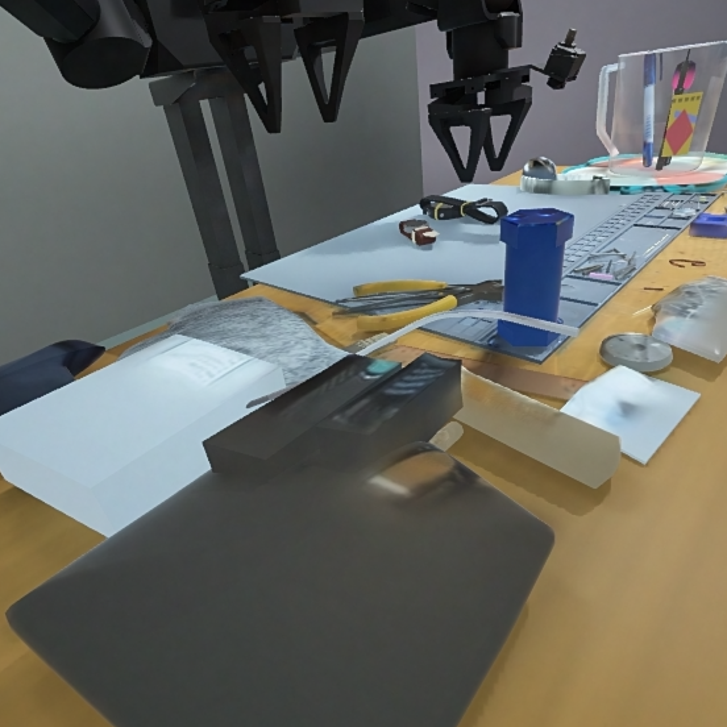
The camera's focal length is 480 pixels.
Operator: Need the farther of the blue holder block at [715, 228] and pixel [349, 433] from the camera. Answer in a sentence.
Robot: The blue holder block at [715, 228] is further.
Operator: Could you estimate how far the clear plastic measuring jug at [659, 129] is from the camera? Give it in cm. Tell me briefly.
Robot: 59.3 cm.
Operator: How far is the blue hexagonal column at [531, 257] from where the picture was taken? Give it in cm. Tell me briefly.
Robot: Roughly 27.8 cm.
Operator: If I drew a straight line from the blue holder block at [715, 228] to the twine roll at [601, 458], how long would it be? Give it in cm. Tell me briefly.
Robot: About 36.6 cm.
Operator: Can you measure pixel [357, 627] to the black strap watch at [455, 207]? Give it in cm. Tell me briefly.
Robot: Around 53.3 cm, point to point.
Operator: depth from camera for the twine roll at [601, 458]
Give it in cm. Tell me briefly.
Robot: 19.2 cm or so.
